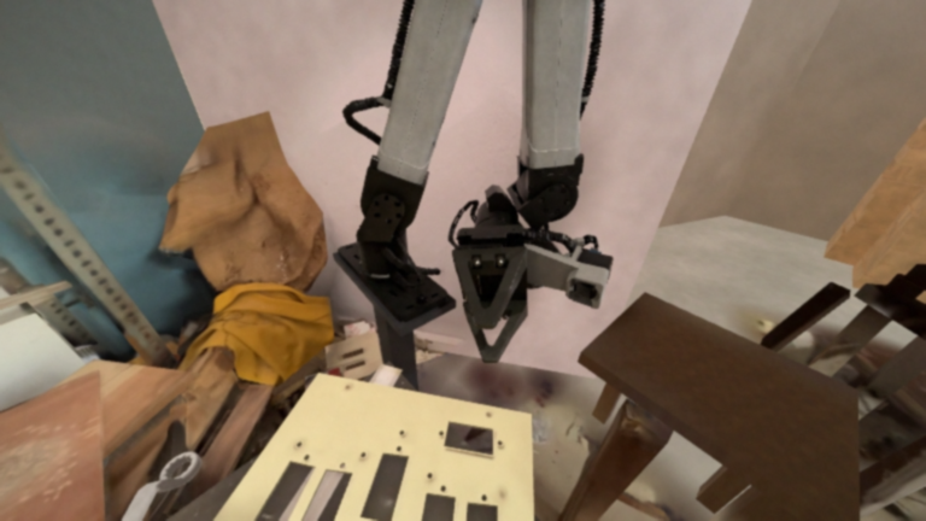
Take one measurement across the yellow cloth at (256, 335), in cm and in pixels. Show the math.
Physical size ≈ 20.1 cm
Edges: (249, 380), (266, 283)
Apparent size = √((266 − 249)² + (380 − 283)²) = 98 px
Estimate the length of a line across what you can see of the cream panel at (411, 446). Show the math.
Physical size ≈ 21.0 cm
Edges: (265, 446), (532, 446)
Apparent size = 532 − 265 = 267 px
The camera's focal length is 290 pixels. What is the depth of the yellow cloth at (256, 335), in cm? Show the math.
Depth = focal length × physical size ÷ apparent size = 290 × 20.1 ÷ 98 = 59.5 cm
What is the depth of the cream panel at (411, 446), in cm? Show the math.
Depth = focal length × physical size ÷ apparent size = 290 × 21.0 ÷ 267 = 22.8 cm
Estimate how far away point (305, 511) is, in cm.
19.2
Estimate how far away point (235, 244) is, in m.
0.674
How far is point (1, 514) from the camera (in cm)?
27.0
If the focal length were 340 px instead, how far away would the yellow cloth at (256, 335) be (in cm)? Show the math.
Depth = focal length × physical size ÷ apparent size = 340 × 20.1 ÷ 98 = 69.7 cm
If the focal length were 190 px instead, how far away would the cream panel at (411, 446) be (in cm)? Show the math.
Depth = focal length × physical size ÷ apparent size = 190 × 21.0 ÷ 267 = 14.9 cm
